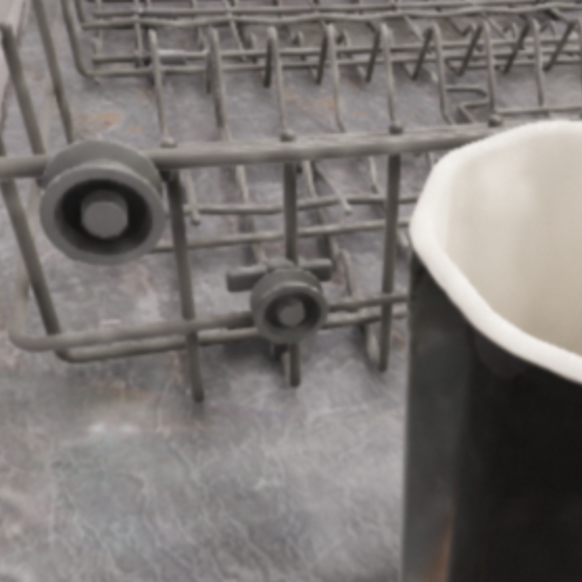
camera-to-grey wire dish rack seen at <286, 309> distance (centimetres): 21.5
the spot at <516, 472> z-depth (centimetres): 11.0
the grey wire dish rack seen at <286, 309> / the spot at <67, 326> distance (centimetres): 10.9
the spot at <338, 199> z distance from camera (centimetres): 32.9
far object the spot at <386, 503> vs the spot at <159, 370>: spot at <159, 370>
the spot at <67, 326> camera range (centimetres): 29.3
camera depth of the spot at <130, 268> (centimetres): 32.1
